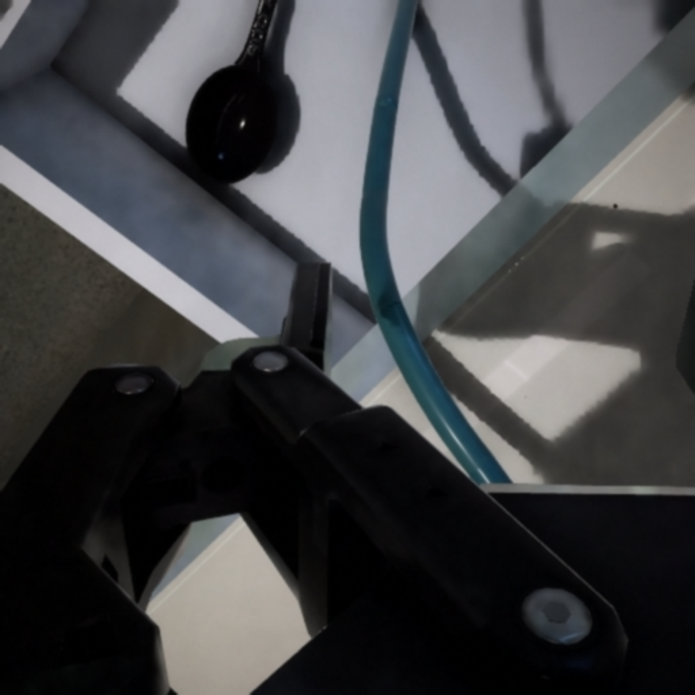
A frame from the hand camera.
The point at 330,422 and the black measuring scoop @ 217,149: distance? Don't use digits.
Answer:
Two hundred ninety-four millimetres
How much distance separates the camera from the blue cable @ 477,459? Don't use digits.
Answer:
Two hundred fourteen millimetres
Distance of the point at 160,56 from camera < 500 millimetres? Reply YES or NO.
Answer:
YES
